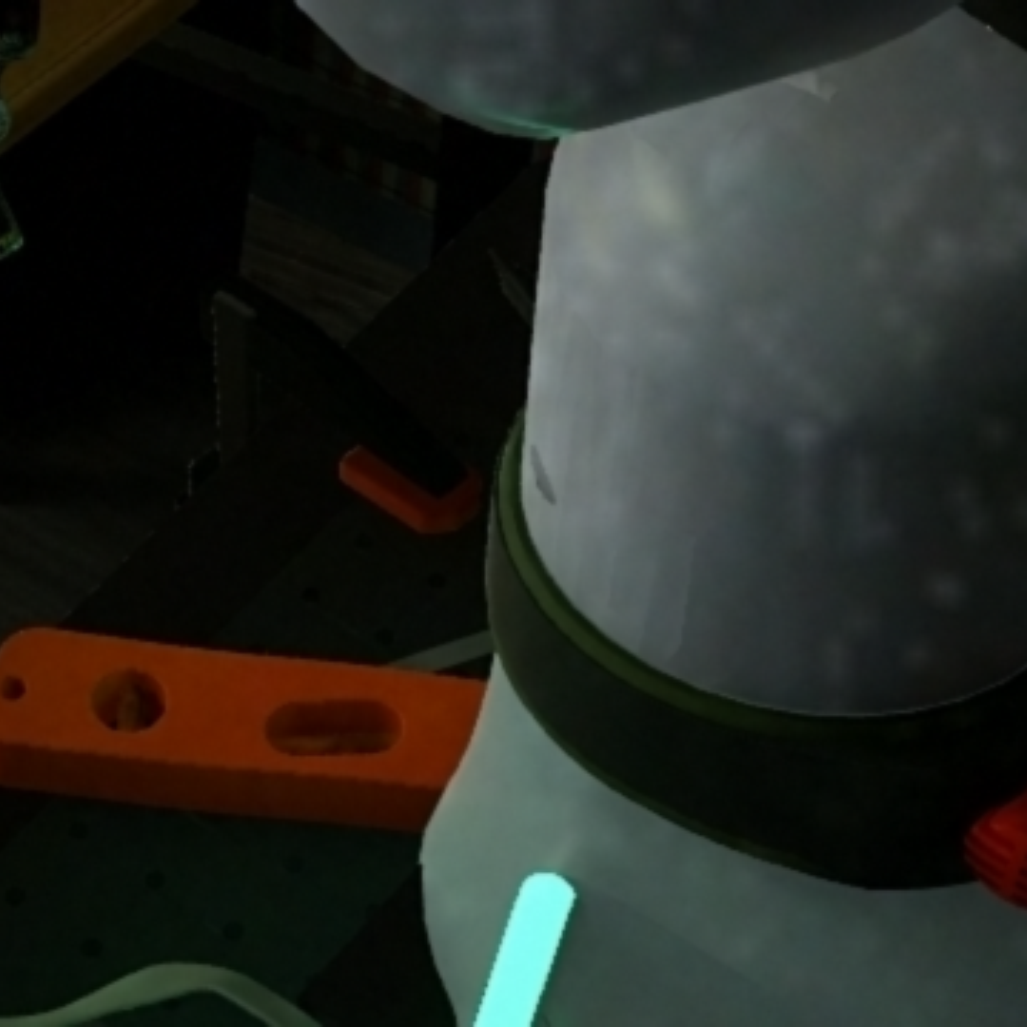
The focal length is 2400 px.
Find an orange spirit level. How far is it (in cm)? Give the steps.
Position in the image: (221, 726)
Opposite edges: (216, 813), (234, 653)
Apparent size = sqrt((234 - 216)^2 + (813 - 653)^2) = 161 px
Real size: about 4.3 cm
Depth = focal length * real size / apparent size = 2400 * 4.3 / 161 = 64.1 cm
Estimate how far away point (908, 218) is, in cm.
37.2
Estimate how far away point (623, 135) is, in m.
0.40
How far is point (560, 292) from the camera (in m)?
0.41
